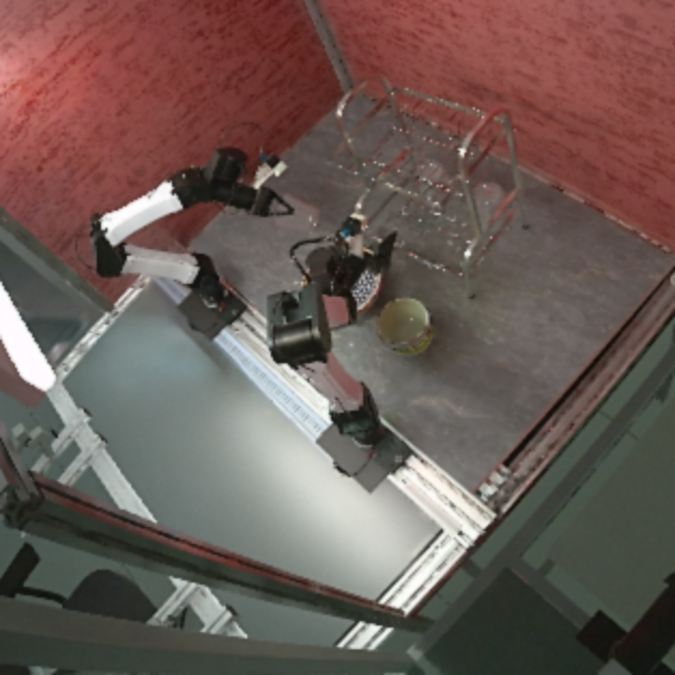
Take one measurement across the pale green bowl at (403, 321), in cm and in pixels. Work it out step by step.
True span ≈ 11.3 cm
Opposite edges: (376, 324), (429, 324)
Span in the image = 429 − 376 = 53 px
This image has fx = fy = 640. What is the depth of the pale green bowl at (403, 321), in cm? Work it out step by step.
Distance = focal length × true span ÷ span in the image = 640 × 11.3 ÷ 53 = 136.5 cm
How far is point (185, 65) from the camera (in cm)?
140.3
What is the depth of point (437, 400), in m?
1.356
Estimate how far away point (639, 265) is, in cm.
135.9
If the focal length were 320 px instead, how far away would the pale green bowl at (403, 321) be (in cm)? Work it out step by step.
Distance = focal length × true span ÷ span in the image = 320 × 11.3 ÷ 53 = 68.2 cm
